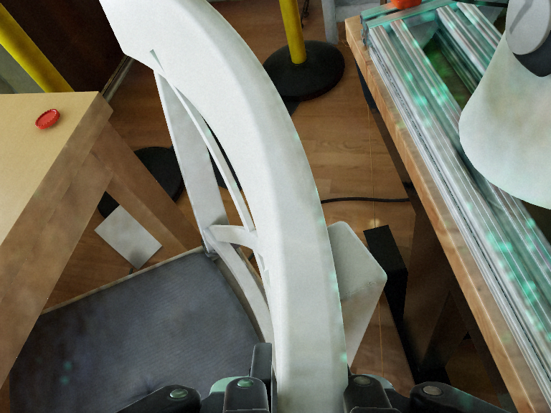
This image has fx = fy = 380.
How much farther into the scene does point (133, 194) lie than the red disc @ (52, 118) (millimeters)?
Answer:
123 mm
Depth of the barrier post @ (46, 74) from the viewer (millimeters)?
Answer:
990 mm
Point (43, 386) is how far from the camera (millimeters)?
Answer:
581 mm
